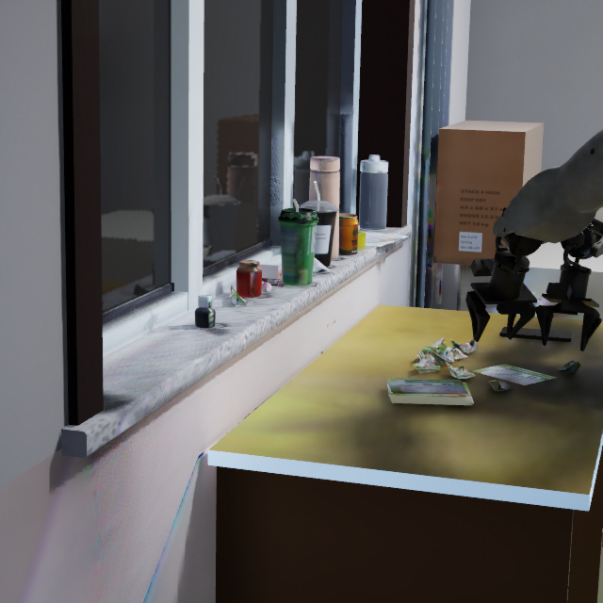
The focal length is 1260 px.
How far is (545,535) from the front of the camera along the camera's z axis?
6.284 feet

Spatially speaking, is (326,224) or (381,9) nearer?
(326,224)

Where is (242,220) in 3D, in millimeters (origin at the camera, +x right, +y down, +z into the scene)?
(-120, -164, 2577)

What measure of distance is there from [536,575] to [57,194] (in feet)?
3.125

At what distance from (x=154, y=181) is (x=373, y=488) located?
2.069 ft

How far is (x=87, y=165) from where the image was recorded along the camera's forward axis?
153.2 centimetres

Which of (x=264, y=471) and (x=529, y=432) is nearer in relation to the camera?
(x=264, y=471)

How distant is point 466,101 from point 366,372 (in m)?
1.920

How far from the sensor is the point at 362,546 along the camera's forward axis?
2006mm

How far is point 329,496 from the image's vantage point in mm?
2006

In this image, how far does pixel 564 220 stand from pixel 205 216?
687 mm

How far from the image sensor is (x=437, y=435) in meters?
2.125

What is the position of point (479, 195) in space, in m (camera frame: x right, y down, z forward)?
(0.486, -0.290, 3.457)

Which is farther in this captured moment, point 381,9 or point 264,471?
point 381,9

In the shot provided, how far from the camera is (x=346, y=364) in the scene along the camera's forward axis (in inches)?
101.87

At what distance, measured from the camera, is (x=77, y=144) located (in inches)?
59.21

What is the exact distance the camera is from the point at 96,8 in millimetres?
1524

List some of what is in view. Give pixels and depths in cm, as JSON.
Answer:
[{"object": "ink bottle", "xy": [202, 317], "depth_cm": 210.0}, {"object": "grey cylindrical container", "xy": [371, 217], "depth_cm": 325.2}, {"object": "green takeaway cup", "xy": [293, 259], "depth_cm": 247.3}]
